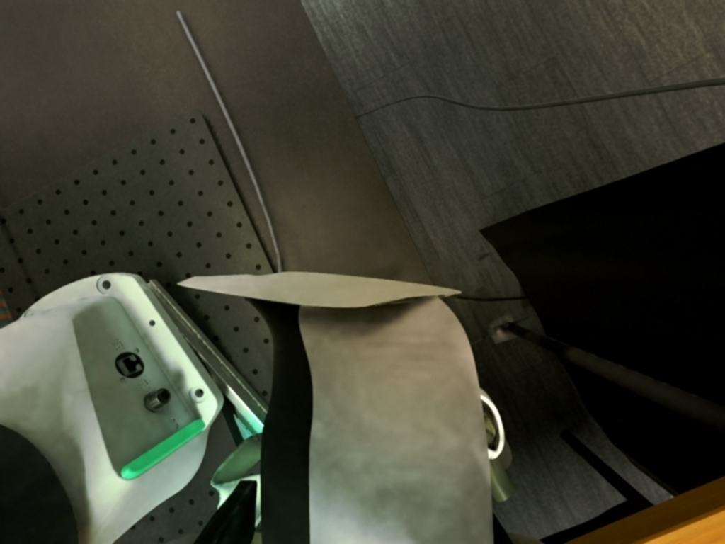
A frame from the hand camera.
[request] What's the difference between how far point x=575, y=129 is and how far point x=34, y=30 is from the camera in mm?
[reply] 759 millimetres
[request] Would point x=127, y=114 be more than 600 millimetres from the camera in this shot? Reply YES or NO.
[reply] NO
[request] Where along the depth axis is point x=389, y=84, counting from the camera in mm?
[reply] 1149 millimetres
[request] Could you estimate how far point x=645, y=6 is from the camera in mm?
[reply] 1078 millimetres
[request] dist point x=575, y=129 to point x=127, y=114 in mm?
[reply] 1390 millimetres
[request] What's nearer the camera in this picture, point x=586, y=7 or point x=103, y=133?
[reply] point x=103, y=133
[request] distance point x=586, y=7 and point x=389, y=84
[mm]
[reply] 803 millimetres
